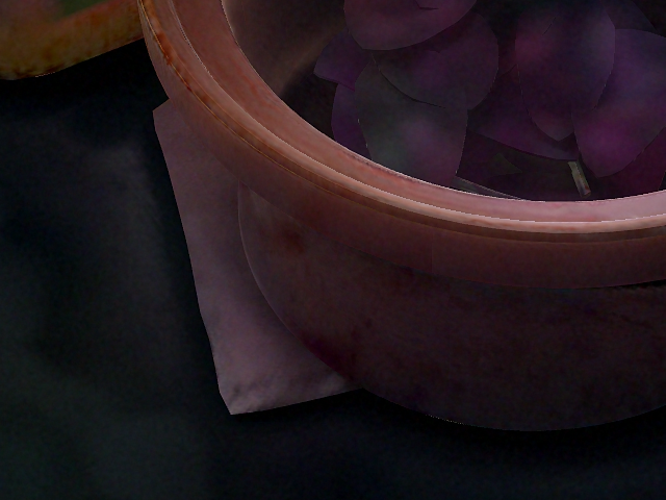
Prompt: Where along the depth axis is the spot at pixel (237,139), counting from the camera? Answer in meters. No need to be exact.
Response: 0.77 metres.

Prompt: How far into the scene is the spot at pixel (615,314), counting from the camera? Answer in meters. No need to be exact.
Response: 0.81 metres.

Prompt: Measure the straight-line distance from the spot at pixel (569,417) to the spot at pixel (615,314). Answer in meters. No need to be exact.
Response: 0.06 metres.

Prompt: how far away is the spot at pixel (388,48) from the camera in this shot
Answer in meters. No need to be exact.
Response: 0.88 metres.

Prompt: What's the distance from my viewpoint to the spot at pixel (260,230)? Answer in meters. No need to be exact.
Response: 0.89 metres.

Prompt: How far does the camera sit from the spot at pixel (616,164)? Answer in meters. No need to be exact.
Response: 0.86 metres.

